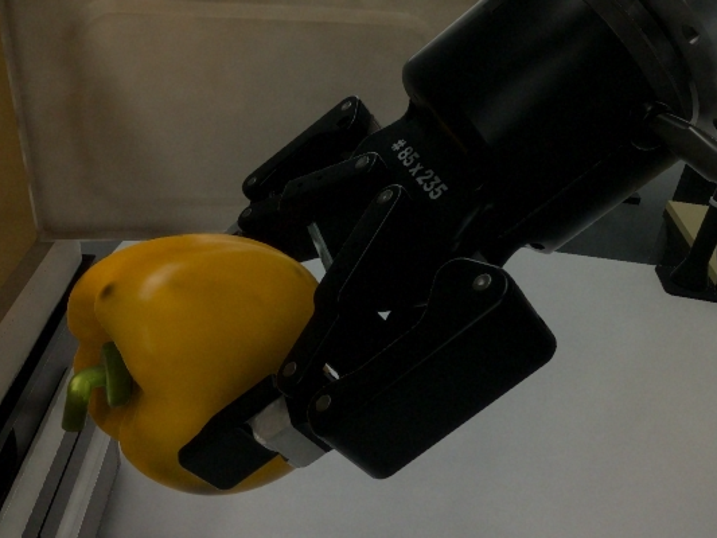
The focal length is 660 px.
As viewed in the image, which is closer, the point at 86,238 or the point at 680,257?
the point at 86,238

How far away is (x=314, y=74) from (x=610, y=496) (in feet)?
1.482

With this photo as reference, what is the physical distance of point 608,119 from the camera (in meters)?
0.171

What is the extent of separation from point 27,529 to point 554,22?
359 millimetres

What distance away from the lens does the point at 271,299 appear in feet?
0.654

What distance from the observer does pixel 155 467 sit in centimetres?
19.1

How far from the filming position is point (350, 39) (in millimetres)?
368

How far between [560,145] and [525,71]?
0.021 m

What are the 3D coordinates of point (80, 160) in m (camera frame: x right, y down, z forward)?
(-0.161, -0.063, 0.377)

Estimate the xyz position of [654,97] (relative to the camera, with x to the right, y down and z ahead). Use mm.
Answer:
(76, -44, 171)

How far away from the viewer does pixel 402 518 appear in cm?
54.5

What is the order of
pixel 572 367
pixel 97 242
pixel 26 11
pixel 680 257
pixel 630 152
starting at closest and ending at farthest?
pixel 630 152 → pixel 26 11 → pixel 572 367 → pixel 97 242 → pixel 680 257

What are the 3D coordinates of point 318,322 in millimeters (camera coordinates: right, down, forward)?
(-11, 15, 181)

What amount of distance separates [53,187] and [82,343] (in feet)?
0.647

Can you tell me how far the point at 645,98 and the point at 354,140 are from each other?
107mm

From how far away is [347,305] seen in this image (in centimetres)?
17.8

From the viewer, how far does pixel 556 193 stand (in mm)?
177

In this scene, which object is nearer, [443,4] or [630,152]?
[630,152]

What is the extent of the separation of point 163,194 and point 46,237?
0.075 meters

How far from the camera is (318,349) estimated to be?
17.4 cm

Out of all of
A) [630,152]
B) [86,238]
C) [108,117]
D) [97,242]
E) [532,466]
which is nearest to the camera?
[630,152]

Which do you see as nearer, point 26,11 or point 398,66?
point 26,11

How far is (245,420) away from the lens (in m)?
0.181
